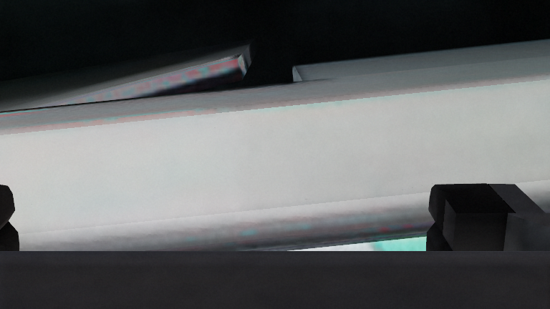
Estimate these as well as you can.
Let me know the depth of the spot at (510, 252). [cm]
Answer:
7.1 centimeters, roughly.
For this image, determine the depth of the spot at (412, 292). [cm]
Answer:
It's 6.0 centimeters away.
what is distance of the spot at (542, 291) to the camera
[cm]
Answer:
6.1 centimeters from the camera.
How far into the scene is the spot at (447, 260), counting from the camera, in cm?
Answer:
Depth: 6.7 centimeters.
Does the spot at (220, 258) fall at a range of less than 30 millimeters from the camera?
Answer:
no
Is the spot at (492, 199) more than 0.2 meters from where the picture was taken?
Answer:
no
